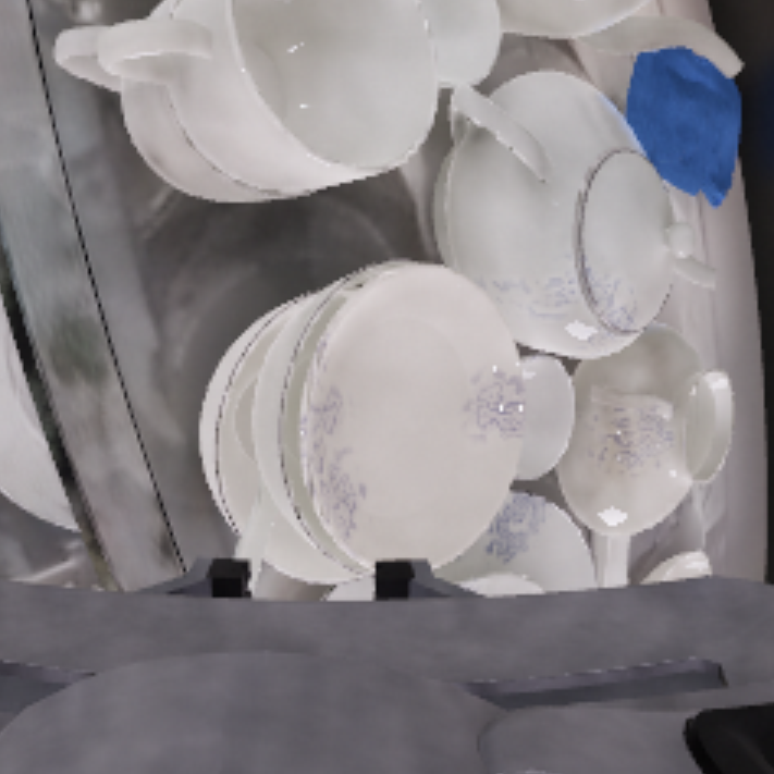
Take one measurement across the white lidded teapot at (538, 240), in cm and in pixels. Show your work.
Physical size ~ 13.7 cm
Opposite edges: (537, 348), (542, 71)
Size in pixels = sqrt((542 - 537)**2 + (348 - 71)**2) = 277 px
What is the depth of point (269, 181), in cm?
23.7
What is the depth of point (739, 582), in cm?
13.4
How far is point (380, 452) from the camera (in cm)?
27.6
